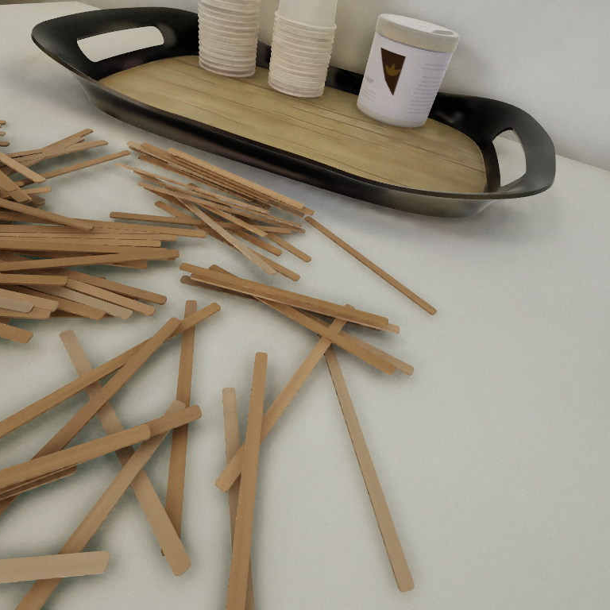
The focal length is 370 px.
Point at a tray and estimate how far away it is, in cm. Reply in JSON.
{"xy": [286, 133], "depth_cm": 35.1}
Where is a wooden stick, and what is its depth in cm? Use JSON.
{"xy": [173, 505], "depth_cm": 12.2}
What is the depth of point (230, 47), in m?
0.418
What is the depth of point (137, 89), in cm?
36.2
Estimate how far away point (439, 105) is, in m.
0.454
